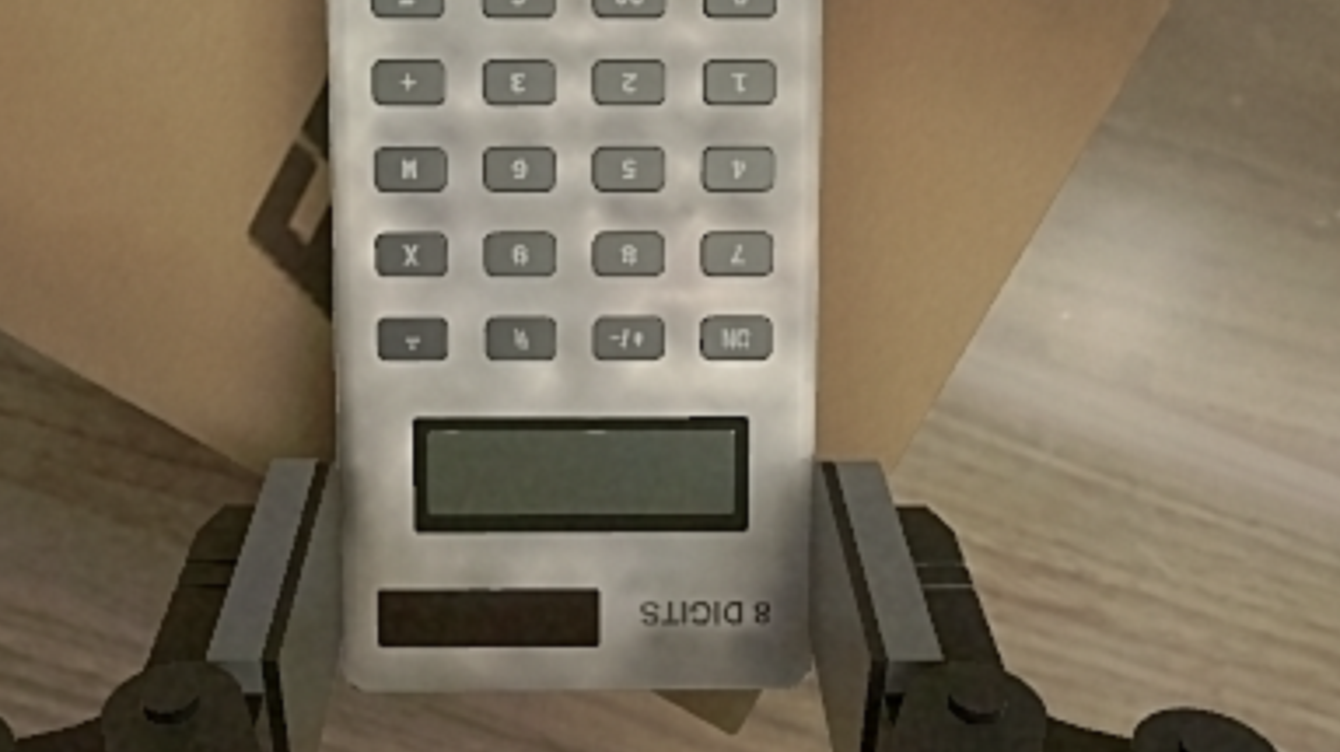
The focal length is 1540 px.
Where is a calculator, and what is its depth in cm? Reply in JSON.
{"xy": [551, 389], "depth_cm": 17.4}
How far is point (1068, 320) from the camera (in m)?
0.287
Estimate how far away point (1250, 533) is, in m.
0.292
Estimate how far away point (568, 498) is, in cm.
17.6
